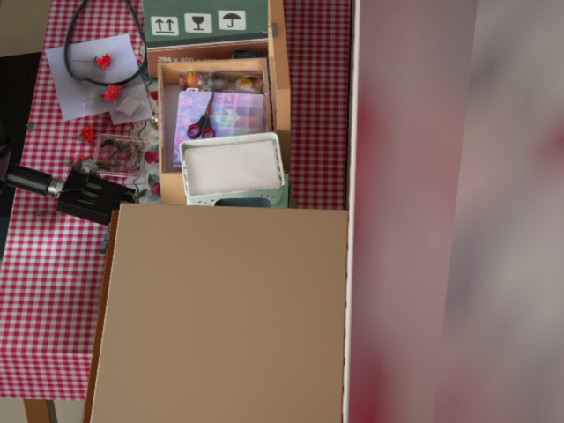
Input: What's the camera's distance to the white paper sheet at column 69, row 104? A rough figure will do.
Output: 4.3 metres.
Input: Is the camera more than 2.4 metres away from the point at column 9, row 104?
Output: Yes.
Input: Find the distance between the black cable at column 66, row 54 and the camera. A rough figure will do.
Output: 4.4 metres.
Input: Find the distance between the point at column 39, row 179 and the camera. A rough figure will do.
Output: 3.9 metres.
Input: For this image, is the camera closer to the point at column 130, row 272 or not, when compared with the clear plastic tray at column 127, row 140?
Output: Yes.
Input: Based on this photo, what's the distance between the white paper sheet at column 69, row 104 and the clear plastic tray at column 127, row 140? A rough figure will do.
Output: 0.2 metres.
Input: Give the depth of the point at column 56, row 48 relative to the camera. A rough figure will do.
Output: 4.4 metres.
